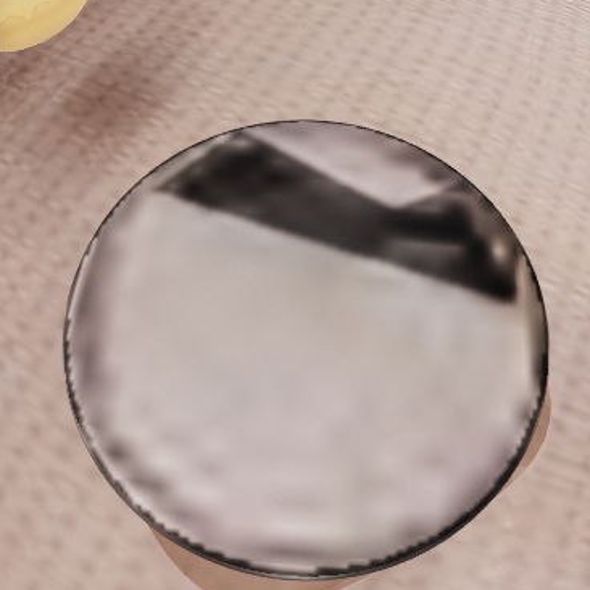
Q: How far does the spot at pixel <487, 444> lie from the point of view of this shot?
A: 6.7 centimeters
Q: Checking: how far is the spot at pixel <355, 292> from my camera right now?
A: 7.5 centimeters
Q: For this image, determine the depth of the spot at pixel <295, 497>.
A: 6.5 centimeters
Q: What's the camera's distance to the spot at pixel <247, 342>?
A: 7.3 centimeters
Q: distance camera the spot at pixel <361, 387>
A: 7.0 centimeters
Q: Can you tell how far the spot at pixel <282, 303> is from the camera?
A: 7.5 centimeters
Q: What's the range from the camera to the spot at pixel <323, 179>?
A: 8.3 centimeters
